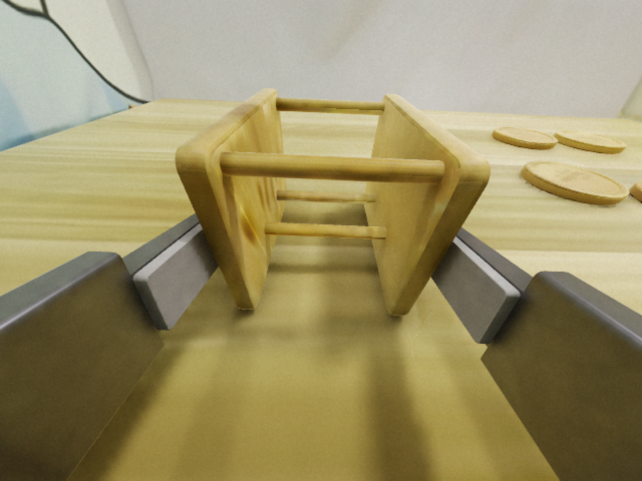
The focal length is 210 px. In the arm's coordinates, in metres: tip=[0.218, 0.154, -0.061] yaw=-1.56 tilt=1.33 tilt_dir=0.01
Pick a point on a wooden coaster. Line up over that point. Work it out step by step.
Wooden coaster: pixel (583, 189)
Where the gripper would land: (322, 276)
Error right in the picture: about 0.221 m
Error up in the picture: about 0.099 m
Picture right, in the arm's axes = (cos(yaw), sin(yaw)) = (cos(-1.56), sin(-1.56)) = (0.011, -1.000)
Picture up, in the arm's axes = (-sin(yaw), cos(yaw)) = (1.000, 0.011)
Move = error right * picture right + error up * picture up = 0.221 * (0.011, -1.000) + 0.099 * (1.000, 0.011) = (0.101, -0.220) m
New position = tip + move = (0.218, 0.154) + (0.101, -0.220) = (0.319, -0.066) m
Distance to move = sqrt(0.101^2 + (-0.220)^2) = 0.242 m
Lined up before moving (within 0.02 m)? 0.242 >= 0.02, so no
